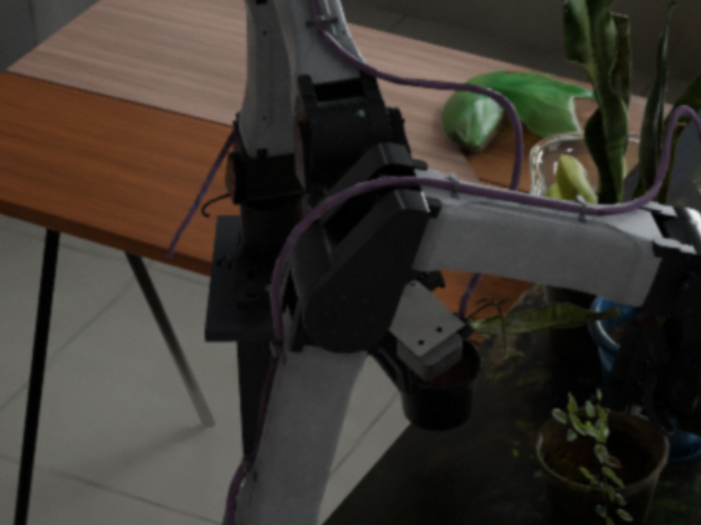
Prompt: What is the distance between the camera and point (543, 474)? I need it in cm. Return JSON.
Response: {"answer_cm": 210}

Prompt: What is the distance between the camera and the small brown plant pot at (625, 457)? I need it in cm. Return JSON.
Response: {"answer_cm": 215}

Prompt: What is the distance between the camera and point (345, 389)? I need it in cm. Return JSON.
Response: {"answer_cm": 177}

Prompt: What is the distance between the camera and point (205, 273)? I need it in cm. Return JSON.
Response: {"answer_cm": 293}

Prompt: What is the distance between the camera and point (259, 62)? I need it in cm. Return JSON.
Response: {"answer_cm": 226}

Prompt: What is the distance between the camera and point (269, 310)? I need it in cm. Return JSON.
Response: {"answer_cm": 241}

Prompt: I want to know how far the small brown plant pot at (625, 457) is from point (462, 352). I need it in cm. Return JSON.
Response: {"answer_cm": 17}

